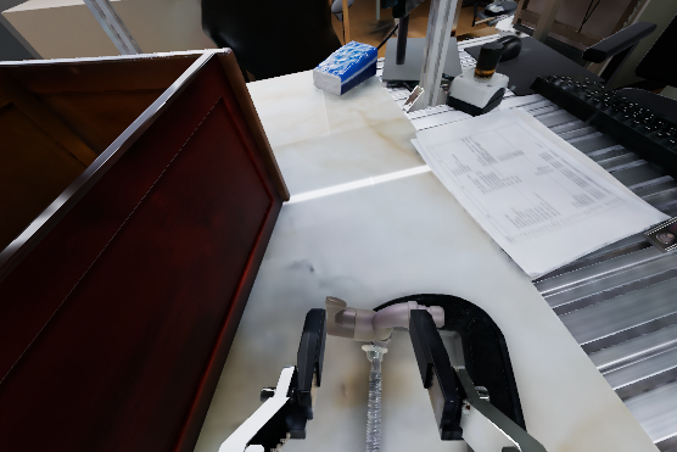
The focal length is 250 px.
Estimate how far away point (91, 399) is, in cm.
14.9
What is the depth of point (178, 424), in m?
0.216
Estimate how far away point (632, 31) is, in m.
0.756
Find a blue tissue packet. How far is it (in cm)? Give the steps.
Location: (326, 74)
Endpoints: (315, 86), (377, 49)
Span in the image = sqrt((377 - 315)**2 + (86 - 49)**2) = 72 px
True span ~ 16.0 cm
Depth = focal length * true span / span in the image = 250 * 16.0 / 72 = 55.6 cm
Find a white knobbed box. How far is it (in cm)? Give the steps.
Location: (480, 83)
Endpoints: (466, 71), (506, 88)
Span in the image = sqrt((506 - 466)**2 + (88 - 71)**2) = 43 px
True span ~ 8.0 cm
Depth = focal length * true span / span in the image = 250 * 8.0 / 43 = 46.5 cm
